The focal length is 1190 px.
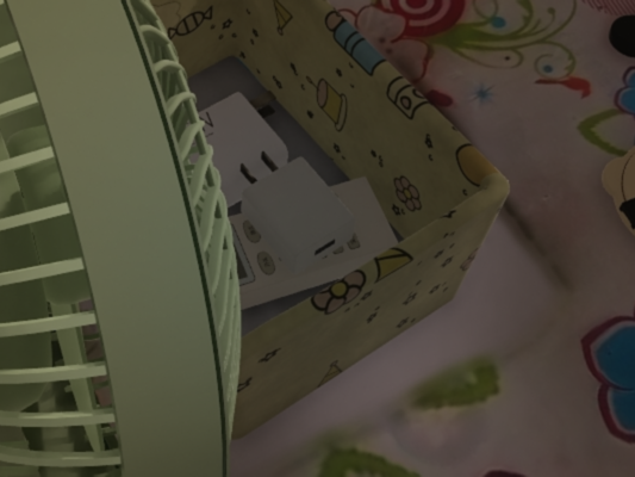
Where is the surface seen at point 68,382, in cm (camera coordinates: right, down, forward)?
(-9.6, 5.5, 45.8)

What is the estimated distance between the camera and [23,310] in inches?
12.48

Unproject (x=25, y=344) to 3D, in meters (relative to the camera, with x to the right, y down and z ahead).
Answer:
(-0.079, 0.029, 0.322)

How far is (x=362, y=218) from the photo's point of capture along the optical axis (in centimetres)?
61.2

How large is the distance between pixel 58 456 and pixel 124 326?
0.038 meters

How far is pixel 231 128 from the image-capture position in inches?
24.55

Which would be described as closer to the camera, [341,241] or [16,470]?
[16,470]

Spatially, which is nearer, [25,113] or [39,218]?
[39,218]

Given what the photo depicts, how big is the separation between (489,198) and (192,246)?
285mm

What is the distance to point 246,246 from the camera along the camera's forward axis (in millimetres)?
598

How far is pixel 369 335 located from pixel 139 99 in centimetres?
32.2

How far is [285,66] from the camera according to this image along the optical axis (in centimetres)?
64.2

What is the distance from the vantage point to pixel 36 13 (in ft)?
0.874

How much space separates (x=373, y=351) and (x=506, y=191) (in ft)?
0.372

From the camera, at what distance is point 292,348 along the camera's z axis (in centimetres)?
51.4

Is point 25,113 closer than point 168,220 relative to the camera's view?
No

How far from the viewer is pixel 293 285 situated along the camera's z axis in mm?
600
